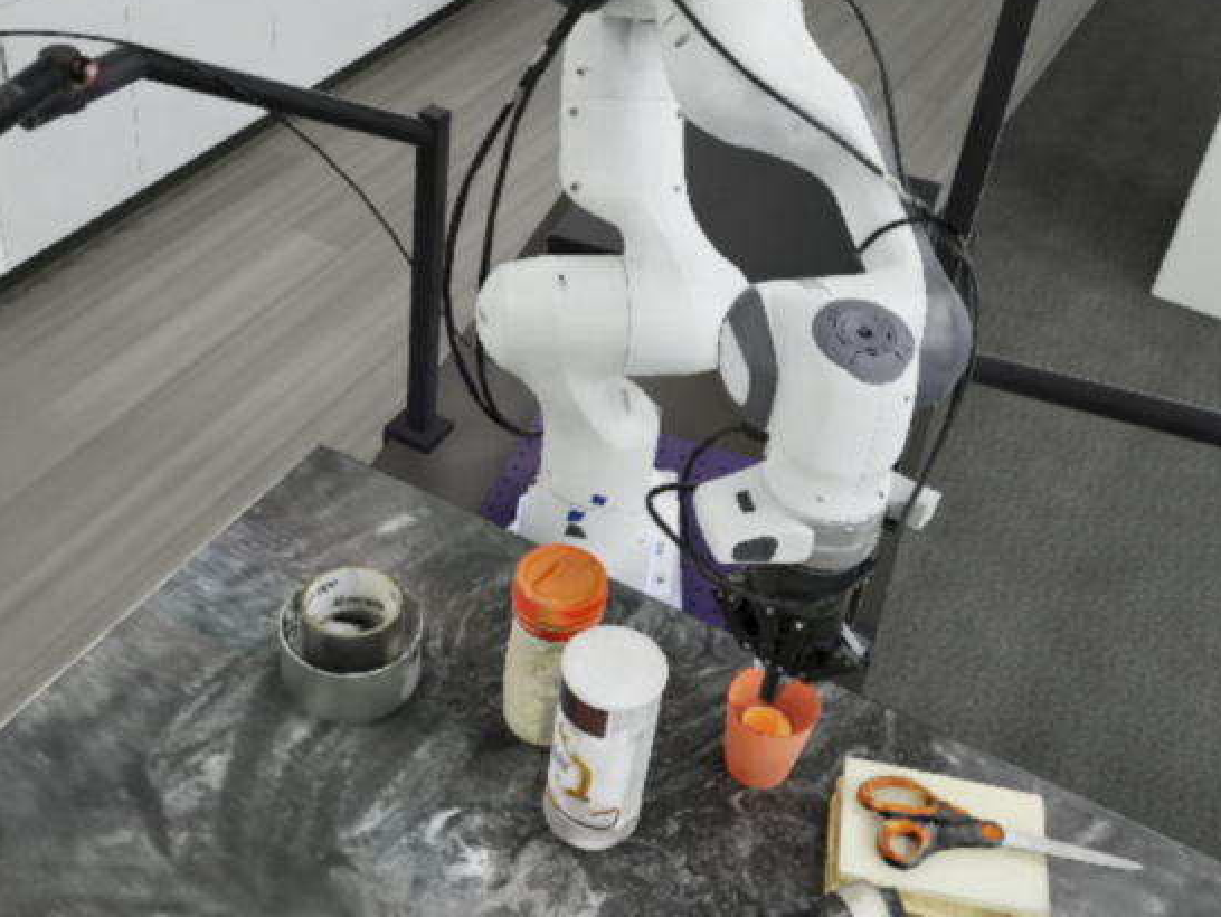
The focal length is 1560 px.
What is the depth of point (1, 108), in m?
1.27
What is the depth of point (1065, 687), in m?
2.72
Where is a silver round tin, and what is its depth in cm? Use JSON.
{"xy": [334, 703], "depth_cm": 127.8}
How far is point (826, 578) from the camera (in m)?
1.10
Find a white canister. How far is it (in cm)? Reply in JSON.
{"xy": [593, 745], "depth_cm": 114.7}
